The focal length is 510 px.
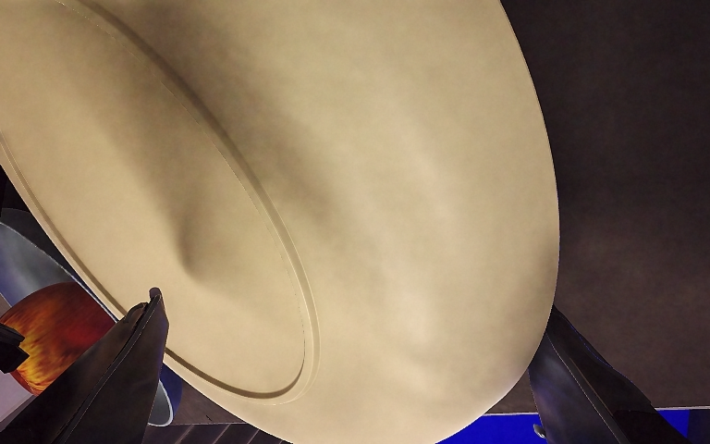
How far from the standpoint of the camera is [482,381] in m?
0.099

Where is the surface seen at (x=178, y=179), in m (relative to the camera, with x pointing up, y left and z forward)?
(0.008, 0.035, 0.102)

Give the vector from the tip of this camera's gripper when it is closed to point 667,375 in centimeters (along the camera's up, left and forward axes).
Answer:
(-2.3, -9.0, 2.4)

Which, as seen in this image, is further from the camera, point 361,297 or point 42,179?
point 42,179

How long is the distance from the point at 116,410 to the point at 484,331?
0.071 m

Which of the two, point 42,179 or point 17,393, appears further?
point 17,393

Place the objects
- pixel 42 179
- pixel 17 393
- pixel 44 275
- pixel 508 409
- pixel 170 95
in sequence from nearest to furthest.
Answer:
pixel 170 95 < pixel 42 179 < pixel 508 409 < pixel 44 275 < pixel 17 393

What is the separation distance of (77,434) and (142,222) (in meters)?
0.052

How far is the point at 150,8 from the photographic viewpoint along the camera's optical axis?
3.08 inches

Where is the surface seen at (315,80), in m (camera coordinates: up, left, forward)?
(0.020, 0.005, 0.070)

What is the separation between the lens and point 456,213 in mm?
76

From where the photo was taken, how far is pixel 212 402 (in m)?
0.371

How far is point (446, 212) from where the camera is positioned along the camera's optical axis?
0.076m

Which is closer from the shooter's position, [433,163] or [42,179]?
[433,163]

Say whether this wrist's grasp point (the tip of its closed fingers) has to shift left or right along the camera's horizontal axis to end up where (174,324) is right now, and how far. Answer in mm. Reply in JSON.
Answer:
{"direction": "left", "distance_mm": 51}

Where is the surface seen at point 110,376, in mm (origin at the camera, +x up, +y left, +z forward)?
(-29, 45, 94)

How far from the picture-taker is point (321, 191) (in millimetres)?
79

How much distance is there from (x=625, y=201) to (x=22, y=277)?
44.3cm

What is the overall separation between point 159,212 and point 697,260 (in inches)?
4.92

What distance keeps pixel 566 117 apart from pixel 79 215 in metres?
0.134

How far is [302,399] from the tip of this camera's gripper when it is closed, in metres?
0.027

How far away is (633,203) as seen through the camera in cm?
11.9

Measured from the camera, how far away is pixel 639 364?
14.6 centimetres

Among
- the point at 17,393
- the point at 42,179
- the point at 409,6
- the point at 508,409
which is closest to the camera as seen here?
the point at 409,6

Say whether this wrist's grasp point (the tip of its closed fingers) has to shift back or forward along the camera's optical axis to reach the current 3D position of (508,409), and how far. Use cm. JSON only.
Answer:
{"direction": "forward", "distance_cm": 7.1}

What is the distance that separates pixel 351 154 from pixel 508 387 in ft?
0.226

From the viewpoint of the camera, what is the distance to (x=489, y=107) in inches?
2.88
